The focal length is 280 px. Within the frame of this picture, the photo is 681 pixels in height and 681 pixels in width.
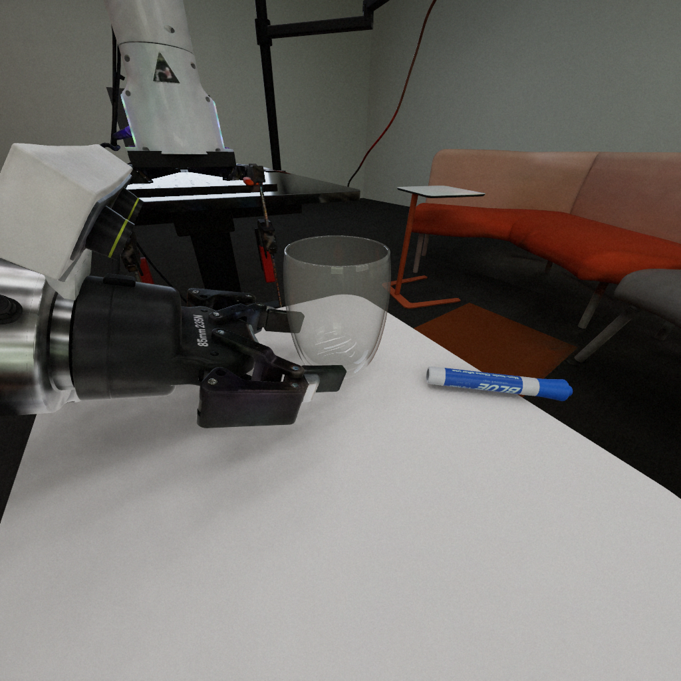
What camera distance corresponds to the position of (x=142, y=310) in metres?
0.157

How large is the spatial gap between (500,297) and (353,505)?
2.055 m

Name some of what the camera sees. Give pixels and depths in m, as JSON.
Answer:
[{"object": "side table", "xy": [458, 192], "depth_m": 1.492}, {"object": "clear glass", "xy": [350, 334], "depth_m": 0.210}, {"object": "blue marker", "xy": [520, 388], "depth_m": 0.241}]

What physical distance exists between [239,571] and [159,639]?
0.120 feet

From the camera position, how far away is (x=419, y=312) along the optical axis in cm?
169.0

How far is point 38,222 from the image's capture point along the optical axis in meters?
0.094

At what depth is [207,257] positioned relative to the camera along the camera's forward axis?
1.774 ft

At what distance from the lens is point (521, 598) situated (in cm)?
13.6

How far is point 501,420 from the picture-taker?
22.6cm

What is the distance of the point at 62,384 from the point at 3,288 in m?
0.053

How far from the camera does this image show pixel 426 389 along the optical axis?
25.5 centimetres

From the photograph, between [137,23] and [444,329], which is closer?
[137,23]

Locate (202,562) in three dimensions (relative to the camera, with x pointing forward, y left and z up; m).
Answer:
(0.147, 0.072, -0.116)

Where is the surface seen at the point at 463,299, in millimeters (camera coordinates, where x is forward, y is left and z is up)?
(1850, -816, 271)

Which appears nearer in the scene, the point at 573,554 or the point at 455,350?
the point at 573,554

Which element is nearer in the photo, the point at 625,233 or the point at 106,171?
the point at 106,171

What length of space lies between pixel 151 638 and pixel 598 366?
5.640 ft

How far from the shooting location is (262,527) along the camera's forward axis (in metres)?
0.161
